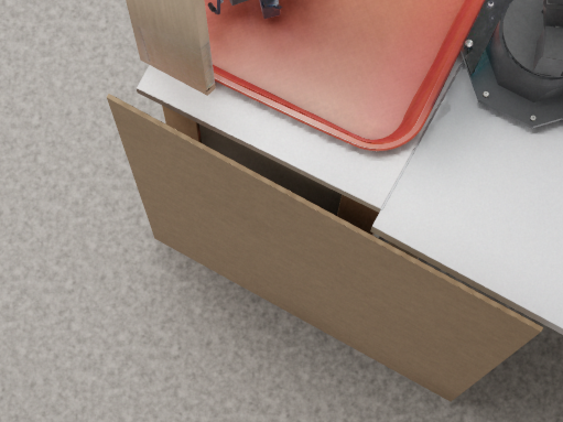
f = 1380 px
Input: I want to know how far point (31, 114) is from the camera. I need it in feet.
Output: 7.4
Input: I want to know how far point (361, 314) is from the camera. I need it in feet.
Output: 6.2
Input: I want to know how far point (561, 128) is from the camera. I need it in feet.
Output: 4.9
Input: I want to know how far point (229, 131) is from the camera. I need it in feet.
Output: 4.9
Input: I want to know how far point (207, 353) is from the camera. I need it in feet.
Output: 7.1
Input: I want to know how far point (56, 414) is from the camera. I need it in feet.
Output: 7.1
